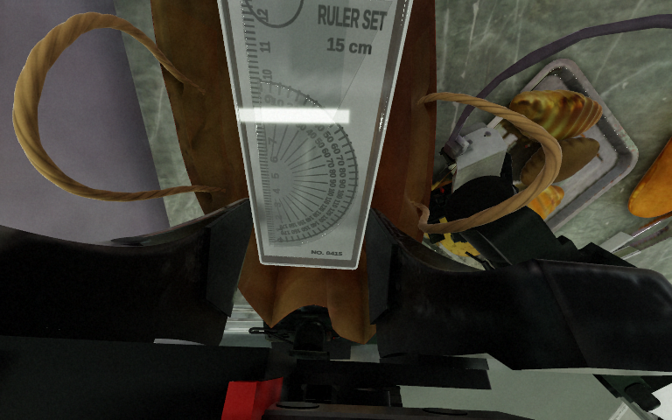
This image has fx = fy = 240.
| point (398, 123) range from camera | 24.6 centimetres |
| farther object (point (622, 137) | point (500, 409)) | point (500, 409) |
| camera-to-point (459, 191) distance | 22.9 centimetres |
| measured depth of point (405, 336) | 7.9 centimetres |
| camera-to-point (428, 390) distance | 65.7 centimetres |
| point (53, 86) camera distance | 30.5 centimetres |
